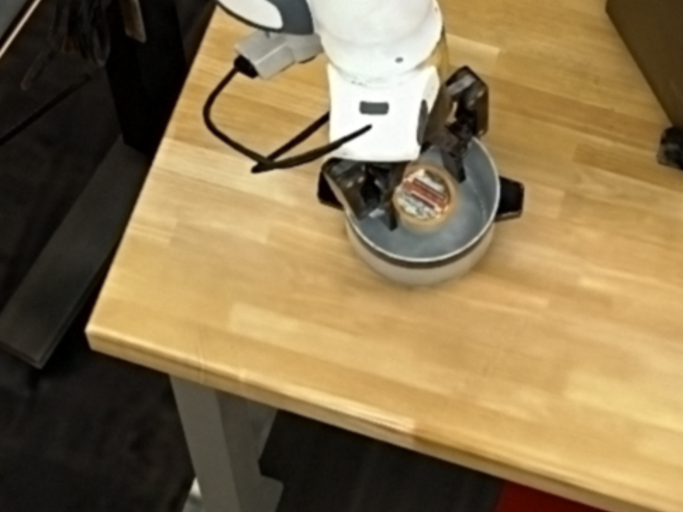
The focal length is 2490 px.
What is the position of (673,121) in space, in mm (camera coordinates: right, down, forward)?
(270, -109, 2026)

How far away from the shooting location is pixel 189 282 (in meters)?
1.996

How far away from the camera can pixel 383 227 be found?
200.6cm

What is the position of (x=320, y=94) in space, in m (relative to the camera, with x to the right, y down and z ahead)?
(-0.017, -0.133, 2.057)

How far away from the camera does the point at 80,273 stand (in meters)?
2.721

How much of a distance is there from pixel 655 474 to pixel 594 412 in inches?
2.67

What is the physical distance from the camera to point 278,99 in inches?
80.96

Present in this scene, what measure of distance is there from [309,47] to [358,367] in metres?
0.273

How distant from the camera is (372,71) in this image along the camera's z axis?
1.758m

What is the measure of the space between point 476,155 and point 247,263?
203 millimetres

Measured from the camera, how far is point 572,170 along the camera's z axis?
2025mm

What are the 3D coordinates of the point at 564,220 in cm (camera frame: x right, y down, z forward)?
(17.9, -2.9, 200.8)

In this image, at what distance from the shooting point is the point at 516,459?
6.338 ft

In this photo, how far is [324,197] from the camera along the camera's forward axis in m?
1.959

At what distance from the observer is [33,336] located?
8.837 ft
